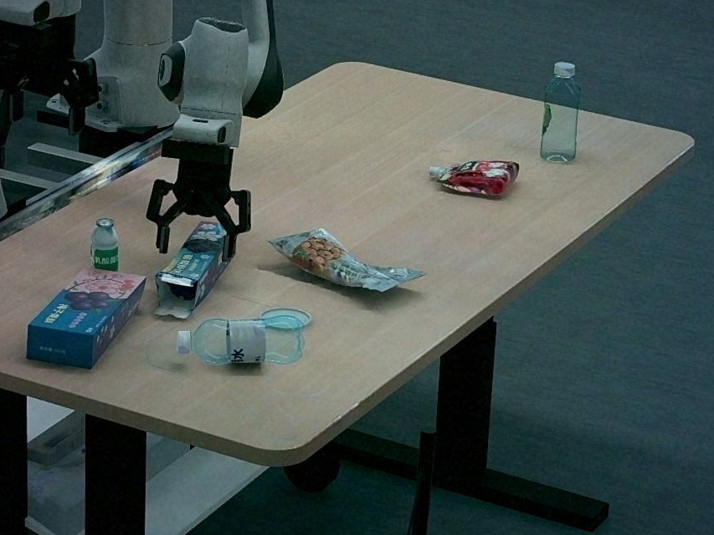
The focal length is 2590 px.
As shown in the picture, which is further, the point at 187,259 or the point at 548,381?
the point at 548,381

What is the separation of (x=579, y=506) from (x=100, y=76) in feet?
3.738

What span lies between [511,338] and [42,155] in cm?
141.5

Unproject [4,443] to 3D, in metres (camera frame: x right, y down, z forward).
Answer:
(-0.545, 0.272, 4.011)

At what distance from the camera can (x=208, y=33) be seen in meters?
3.634

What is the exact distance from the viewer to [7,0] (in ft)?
10.682

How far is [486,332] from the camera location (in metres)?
4.518

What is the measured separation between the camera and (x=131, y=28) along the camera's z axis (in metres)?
4.179

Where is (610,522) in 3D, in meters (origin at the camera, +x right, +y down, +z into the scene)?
(0.447, 0.450, 4.565)

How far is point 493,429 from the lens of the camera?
4.881 meters

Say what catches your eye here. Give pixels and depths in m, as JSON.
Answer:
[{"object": "white bottle", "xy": [101, 236], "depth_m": 3.587}, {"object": "blue box", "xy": [202, 265], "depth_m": 3.641}, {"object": "silver snack bag", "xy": [314, 249], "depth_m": 3.731}, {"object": "clear bottle", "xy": [557, 126], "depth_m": 4.188}, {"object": "red jelly drink pouch", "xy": [496, 182], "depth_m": 4.039}]

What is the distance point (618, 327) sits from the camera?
5337mm

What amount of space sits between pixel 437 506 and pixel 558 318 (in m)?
0.878

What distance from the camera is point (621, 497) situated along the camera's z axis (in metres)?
4.651

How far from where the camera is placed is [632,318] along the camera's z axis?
17.661ft

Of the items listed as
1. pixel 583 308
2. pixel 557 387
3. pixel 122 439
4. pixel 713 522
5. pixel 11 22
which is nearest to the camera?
pixel 11 22

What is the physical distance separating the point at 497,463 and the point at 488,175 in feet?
2.847

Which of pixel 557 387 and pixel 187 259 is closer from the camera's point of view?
pixel 187 259
